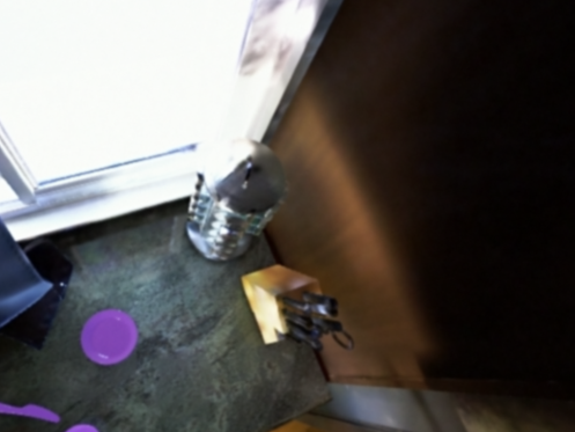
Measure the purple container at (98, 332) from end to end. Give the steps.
Real size ≈ 11.9 cm
Edge pixels: (90, 318), (127, 355)
Apparent size = √((127 - 90)² + (355 - 318)²) = 52 px
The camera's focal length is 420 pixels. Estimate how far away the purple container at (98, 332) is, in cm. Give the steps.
Depth = focal length × real size / apparent size = 420 × 11.9 / 52 = 96.1 cm
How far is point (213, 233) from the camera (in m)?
1.020
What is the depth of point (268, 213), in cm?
95.4
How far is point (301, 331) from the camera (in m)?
0.820
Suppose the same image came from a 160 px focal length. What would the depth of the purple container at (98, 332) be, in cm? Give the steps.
Depth = focal length × real size / apparent size = 160 × 11.9 / 52 = 36.6 cm
